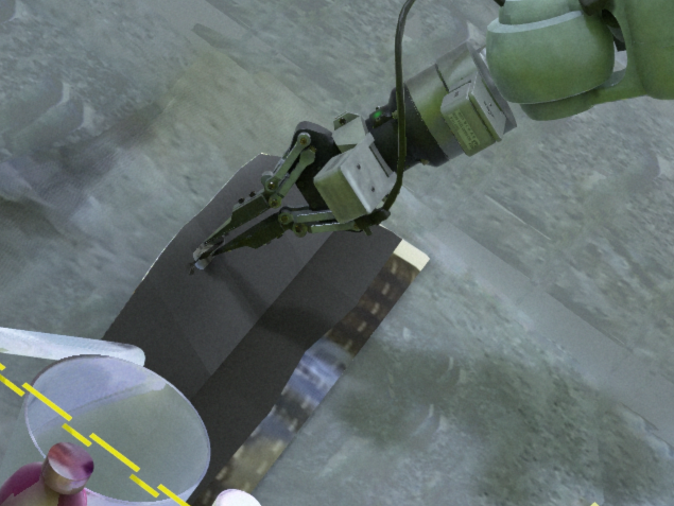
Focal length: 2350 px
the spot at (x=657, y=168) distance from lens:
2.2 meters.
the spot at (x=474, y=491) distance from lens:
1.8 meters.
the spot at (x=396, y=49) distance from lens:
1.7 meters.
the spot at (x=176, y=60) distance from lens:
2.0 meters.
